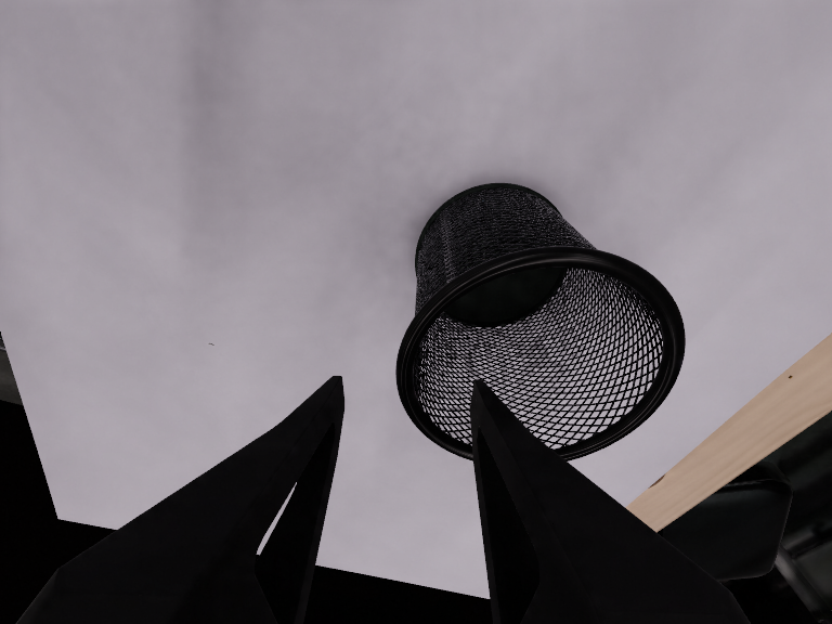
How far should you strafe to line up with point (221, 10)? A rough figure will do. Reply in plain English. About 8 cm left.
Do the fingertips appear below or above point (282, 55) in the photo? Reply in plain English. The fingertips appear below point (282, 55) in the photo.
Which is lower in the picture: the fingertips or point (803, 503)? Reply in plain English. Point (803, 503) is lower in the picture.
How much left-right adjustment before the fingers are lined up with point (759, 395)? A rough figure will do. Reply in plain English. I'd say 27 cm right.
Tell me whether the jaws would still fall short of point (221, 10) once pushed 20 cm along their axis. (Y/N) N.
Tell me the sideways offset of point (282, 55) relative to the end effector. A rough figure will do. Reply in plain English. Roughly 6 cm left.
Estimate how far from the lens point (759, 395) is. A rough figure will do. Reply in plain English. It's roughly 28 cm from the lens.
